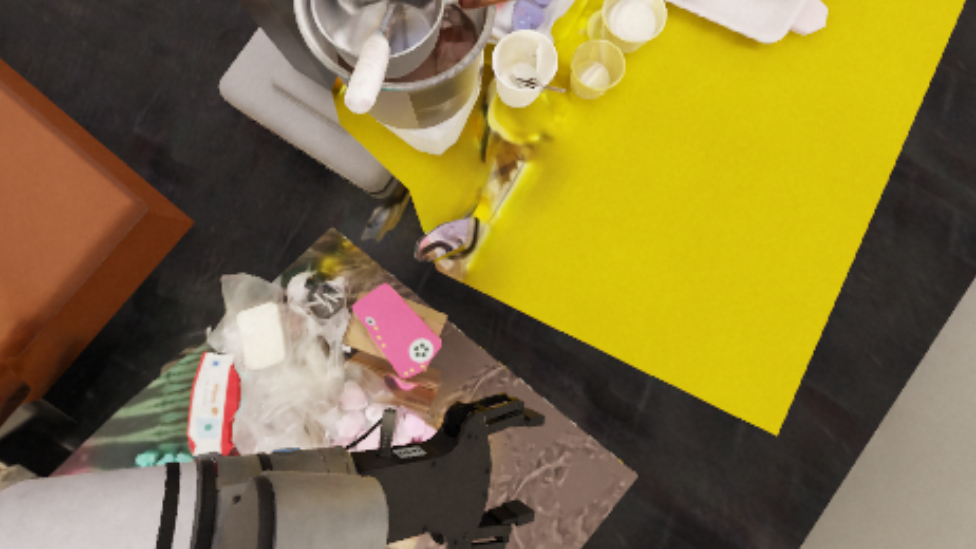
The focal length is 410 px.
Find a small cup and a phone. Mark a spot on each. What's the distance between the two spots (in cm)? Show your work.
Small cup: pixel (590, 58), depth ≈ 45.3 cm
Phone: pixel (398, 324), depth ≈ 67.9 cm
Gap in the image plane ≈ 42.9 cm
Depth gap = 67.9 − 45.3 = 22.6 cm
Distance = √(gap in the image plane² + depth gap²) = √(42.9² + 22.6²) = 48.5 cm
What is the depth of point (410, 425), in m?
0.715
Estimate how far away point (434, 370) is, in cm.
84.5
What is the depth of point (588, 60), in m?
0.456
